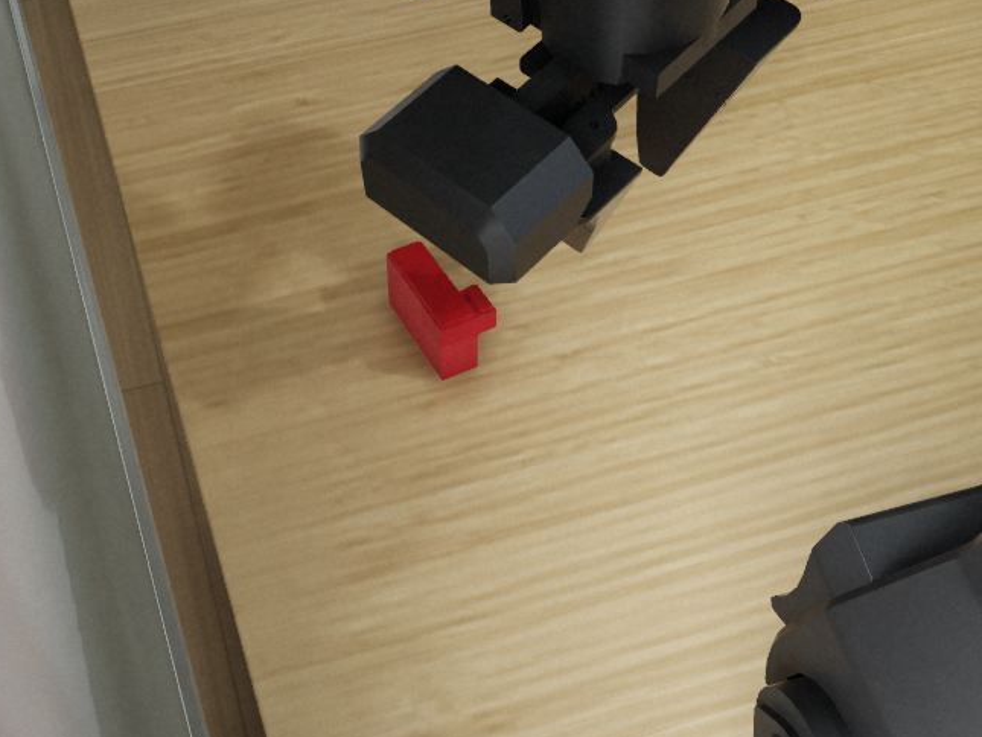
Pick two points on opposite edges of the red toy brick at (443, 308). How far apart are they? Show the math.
Actual size ≈ 5.4 cm
Opposite edges: (401, 246), (477, 358)
Size in pixels = √((477 - 401)² + (358 - 246)²) = 135 px
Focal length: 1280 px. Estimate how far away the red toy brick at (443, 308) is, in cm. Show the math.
Distance from the camera = focal length · actual size / size in pixels = 1280 · 5.4 / 135 = 51.2 cm
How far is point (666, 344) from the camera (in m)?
0.51
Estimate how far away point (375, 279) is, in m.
0.54
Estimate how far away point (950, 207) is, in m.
0.56
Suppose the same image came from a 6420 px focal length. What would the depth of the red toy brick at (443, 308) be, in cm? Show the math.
Distance from the camera = focal length · actual size / size in pixels = 6420 · 5.4 / 135 = 256.8 cm
